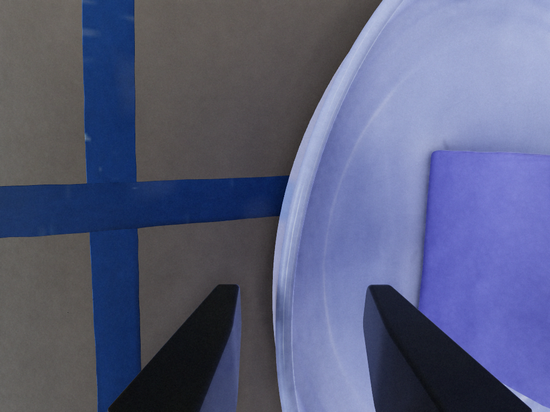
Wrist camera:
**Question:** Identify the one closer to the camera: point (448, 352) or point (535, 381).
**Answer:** Point (448, 352).

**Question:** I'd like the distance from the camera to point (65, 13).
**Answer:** 9.6 cm.

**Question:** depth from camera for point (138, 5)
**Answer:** 10.2 cm.

